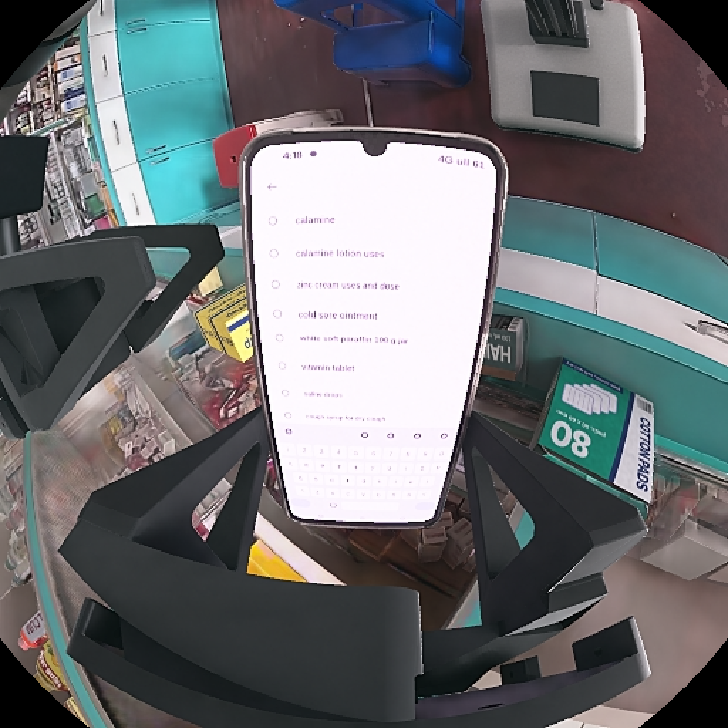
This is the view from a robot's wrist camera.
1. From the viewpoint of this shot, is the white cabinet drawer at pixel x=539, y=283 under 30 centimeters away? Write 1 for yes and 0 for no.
0
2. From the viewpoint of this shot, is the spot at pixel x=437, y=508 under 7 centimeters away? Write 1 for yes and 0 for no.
0
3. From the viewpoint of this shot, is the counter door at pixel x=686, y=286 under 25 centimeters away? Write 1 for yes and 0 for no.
0
